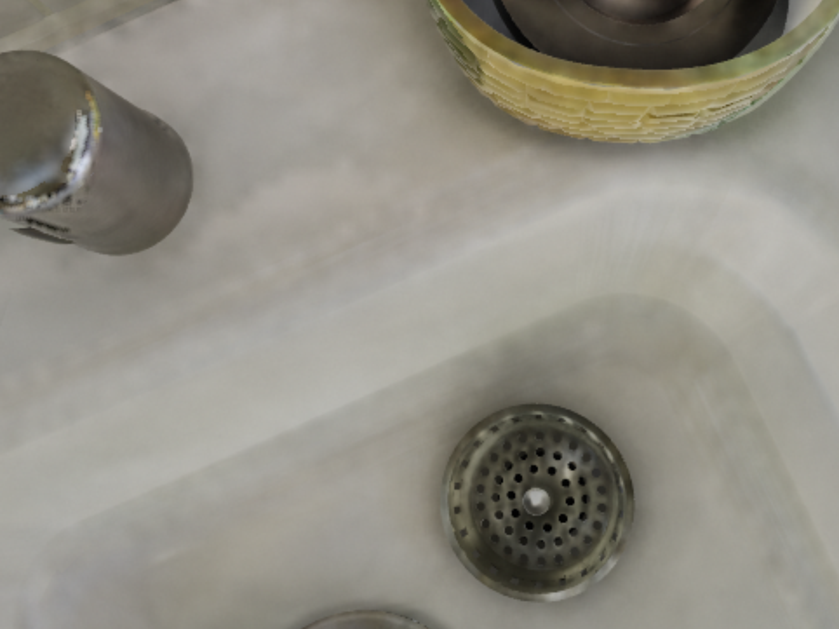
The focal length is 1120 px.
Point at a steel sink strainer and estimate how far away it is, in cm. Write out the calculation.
Position in the image: (549, 504)
Edges: (537, 404), (537, 602)
Apparent span = 602 - 404 = 198 px
Physical span: about 8.3 cm
Depth = focal length * physical span / apparent span = 1120 * 8.3 / 198 = 46.9 cm
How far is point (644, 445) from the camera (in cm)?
50.7
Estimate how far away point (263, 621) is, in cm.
51.0
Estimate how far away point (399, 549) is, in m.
0.510
